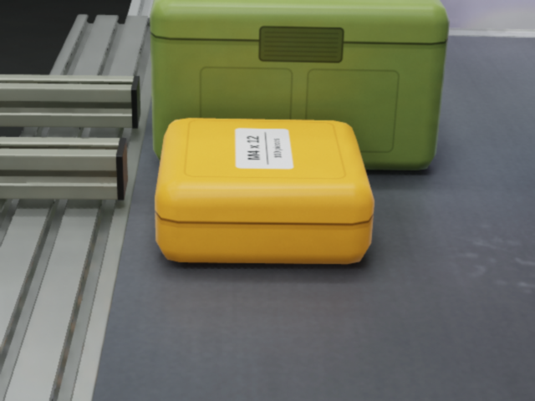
the yellow-orange container, width
11.6cm

